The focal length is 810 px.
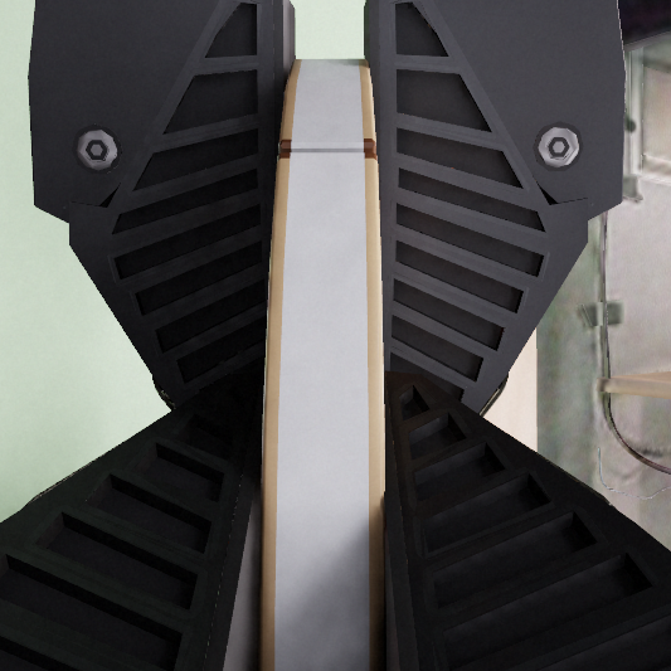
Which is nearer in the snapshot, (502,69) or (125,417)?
(502,69)

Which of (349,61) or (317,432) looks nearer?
(317,432)

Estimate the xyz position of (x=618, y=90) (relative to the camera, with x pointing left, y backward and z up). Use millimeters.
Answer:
(-32, -91, 28)

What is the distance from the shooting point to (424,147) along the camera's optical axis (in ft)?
0.308

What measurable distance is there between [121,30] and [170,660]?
0.068 meters

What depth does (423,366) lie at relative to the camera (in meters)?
0.100

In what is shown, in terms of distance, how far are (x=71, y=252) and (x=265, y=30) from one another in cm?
15.8

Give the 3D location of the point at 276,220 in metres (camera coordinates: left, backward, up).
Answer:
(0.005, -0.068, 0.010)

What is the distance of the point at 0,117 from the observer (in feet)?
0.715

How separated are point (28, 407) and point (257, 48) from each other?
6.52 inches

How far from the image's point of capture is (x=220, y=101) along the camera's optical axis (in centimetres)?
9.2

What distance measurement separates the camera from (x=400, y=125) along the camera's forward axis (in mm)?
92

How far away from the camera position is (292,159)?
7.2cm

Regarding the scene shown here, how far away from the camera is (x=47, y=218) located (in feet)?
0.746

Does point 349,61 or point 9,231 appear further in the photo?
point 9,231

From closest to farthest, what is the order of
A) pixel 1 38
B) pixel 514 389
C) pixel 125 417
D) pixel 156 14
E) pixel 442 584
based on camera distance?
pixel 442 584 < pixel 156 14 < pixel 1 38 < pixel 125 417 < pixel 514 389

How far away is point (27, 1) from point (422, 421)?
0.204 metres

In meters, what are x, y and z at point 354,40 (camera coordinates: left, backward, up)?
(-0.007, -0.292, 0.107)

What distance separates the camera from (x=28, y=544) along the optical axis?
55 millimetres

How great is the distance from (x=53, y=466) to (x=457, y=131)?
7.06 inches

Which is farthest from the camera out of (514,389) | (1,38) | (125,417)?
(514,389)

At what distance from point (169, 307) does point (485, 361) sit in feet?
0.128

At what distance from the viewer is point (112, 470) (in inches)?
2.42
